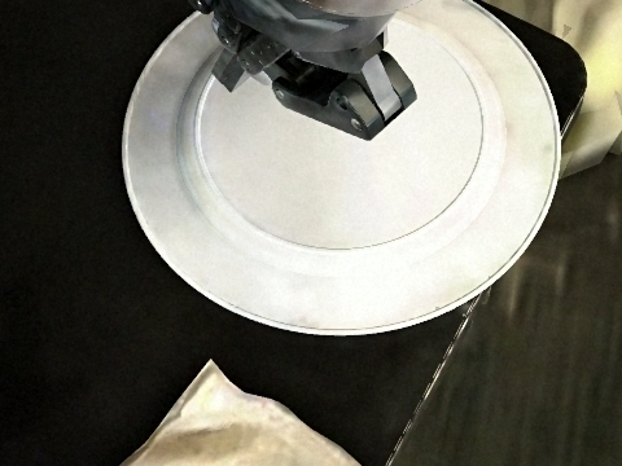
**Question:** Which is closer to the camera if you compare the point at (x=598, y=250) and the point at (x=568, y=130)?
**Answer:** point at (x=568, y=130)

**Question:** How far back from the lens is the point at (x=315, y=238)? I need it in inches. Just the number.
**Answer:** 30.2

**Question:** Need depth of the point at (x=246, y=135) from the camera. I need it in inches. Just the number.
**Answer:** 31.3

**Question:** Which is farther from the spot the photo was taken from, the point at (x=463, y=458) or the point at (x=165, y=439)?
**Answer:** point at (x=463, y=458)

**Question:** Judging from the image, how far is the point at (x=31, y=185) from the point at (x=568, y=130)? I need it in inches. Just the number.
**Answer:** 9.4

